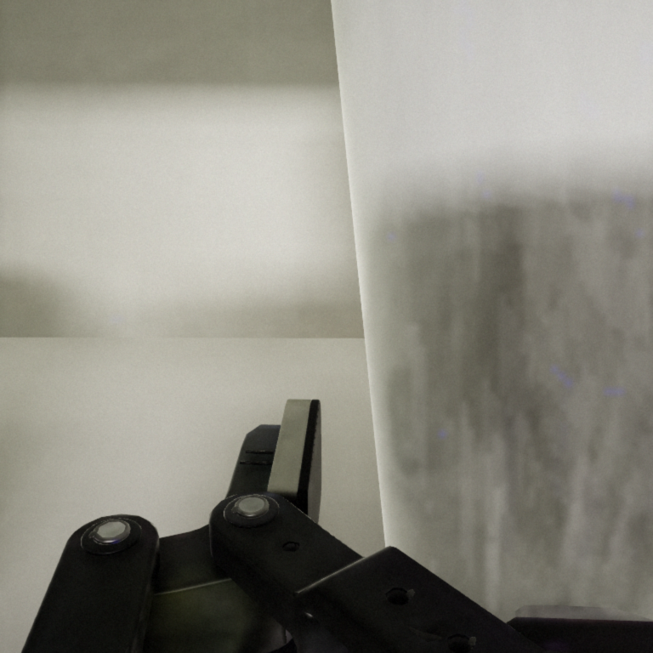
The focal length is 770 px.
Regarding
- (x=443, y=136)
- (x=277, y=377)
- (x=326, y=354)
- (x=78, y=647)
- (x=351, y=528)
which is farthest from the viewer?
(x=326, y=354)

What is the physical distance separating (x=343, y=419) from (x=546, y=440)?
0.526ft

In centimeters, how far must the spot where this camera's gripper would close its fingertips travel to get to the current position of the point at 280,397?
13.9

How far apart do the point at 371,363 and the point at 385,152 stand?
0.139 ft

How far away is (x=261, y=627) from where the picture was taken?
4.19 inches

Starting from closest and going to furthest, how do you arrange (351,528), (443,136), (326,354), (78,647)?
1. (78,647)
2. (443,136)
3. (351,528)
4. (326,354)

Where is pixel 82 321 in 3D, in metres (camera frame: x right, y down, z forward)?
(-0.110, -0.002, 0.344)

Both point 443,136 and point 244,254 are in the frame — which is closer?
point 443,136

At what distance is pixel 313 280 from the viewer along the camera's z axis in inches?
13.29

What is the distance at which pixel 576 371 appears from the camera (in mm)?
108

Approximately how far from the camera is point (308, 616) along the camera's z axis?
3.48 inches

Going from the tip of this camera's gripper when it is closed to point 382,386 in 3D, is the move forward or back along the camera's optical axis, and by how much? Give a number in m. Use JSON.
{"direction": "back", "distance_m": 0.027}

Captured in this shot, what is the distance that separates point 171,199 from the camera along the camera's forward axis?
12.79 inches

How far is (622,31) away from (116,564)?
0.088 meters

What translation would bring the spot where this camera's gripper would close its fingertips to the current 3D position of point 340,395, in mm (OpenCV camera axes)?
(-37, 6, 127)

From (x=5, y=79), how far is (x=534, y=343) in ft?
0.899

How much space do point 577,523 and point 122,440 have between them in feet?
0.572

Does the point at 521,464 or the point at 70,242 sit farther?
the point at 70,242

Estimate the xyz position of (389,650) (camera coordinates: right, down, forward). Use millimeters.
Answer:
(6, 32, 76)

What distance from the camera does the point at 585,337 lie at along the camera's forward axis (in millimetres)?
106

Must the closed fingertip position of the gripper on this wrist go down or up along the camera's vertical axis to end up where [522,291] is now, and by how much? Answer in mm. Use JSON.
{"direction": "up", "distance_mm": 25}

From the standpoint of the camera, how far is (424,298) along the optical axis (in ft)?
0.384

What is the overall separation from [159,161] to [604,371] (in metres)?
0.250

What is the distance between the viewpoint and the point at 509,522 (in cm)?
12.4

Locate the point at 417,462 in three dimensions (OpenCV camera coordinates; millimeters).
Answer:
(16, 24, 132)

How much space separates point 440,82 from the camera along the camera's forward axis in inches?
3.99
